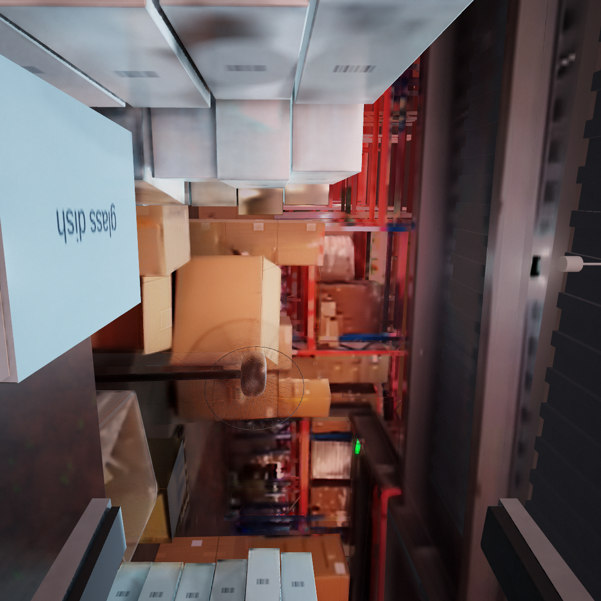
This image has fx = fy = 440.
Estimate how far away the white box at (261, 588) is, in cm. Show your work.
Actual size ≈ 6.3 cm
Edge pixels: (245, 588), (280, 588)
Apparent size = 280 − 245 = 35 px
Distance = focal length × actual size ÷ apparent size = 440 × 6.3 ÷ 35 = 79.2 cm
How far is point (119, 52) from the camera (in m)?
0.229
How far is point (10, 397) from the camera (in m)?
0.634
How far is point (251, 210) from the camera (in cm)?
62.3
